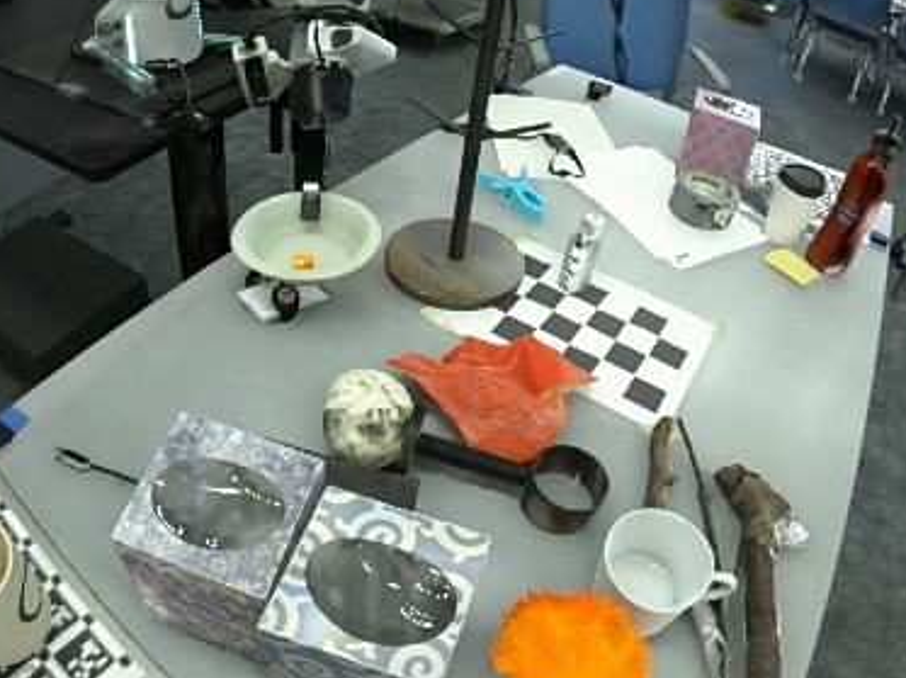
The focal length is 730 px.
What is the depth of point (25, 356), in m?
1.356
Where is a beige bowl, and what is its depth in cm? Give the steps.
Pixel: (336, 234)
Endpoints: (230, 239), (380, 239)
Size in pixels = 380 - 230 = 150 px
Actual size ~ 15.8 cm
Distance = focal length * actual size / size in pixels = 730 * 15.8 / 150 = 76.9 cm
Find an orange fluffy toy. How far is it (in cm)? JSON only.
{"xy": [589, 676], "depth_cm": 44.9}
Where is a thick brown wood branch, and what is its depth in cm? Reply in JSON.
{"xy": [766, 667], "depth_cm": 52.1}
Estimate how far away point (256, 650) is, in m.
0.461
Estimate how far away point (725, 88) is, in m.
1.884
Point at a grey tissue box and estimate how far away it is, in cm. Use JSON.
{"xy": [375, 659], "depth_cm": 37.6}
